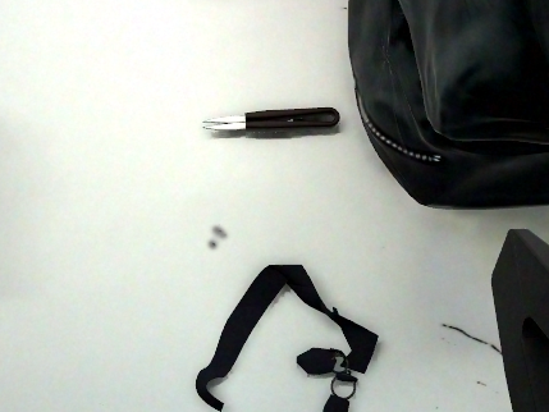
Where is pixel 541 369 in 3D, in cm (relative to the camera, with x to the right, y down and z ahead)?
(4.2, 2.6, 9.8)

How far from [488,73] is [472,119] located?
38 millimetres

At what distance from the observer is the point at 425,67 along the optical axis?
0.386 meters

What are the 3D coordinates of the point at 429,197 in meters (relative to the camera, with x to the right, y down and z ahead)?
(0.114, -0.006, 0.459)

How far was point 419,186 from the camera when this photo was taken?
459 millimetres

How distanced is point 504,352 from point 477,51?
0.795ft

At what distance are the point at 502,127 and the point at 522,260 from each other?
268 millimetres

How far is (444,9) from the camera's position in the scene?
0.346 meters

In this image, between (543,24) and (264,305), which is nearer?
(543,24)

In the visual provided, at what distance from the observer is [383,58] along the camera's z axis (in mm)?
435

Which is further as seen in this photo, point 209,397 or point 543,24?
point 209,397

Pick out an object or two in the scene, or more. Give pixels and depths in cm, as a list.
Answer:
- black strap (303, 284): 44.0 cm
- dark brown thread snips (251, 123): 47.5 cm

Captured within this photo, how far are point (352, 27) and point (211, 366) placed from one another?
268mm

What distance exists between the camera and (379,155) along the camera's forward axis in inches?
18.33

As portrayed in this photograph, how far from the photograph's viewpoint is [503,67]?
308 mm

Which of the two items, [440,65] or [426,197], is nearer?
[440,65]

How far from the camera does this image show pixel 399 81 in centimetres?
41.5

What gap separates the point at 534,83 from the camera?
306 mm
